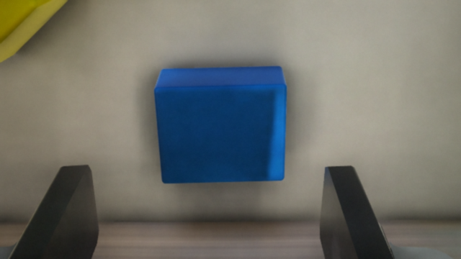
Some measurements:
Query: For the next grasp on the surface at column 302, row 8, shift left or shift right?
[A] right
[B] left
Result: [A]
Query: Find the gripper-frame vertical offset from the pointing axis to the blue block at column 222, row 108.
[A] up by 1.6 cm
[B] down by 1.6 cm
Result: [A]
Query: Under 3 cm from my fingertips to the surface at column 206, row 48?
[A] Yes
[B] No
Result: [B]
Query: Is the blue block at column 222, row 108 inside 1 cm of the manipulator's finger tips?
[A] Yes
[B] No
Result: [B]
